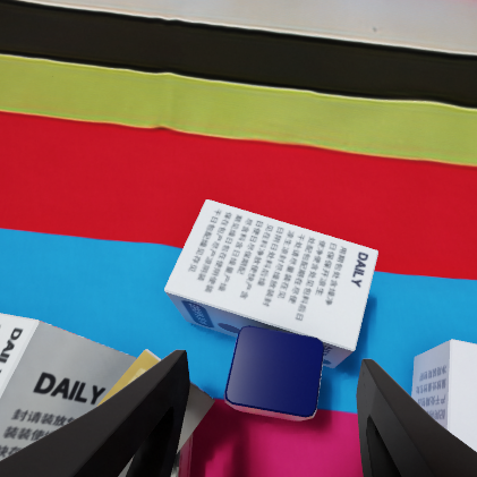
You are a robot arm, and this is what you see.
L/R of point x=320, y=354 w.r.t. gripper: right
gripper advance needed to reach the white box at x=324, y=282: 3.6 centimetres
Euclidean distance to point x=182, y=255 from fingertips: 5.5 centimetres
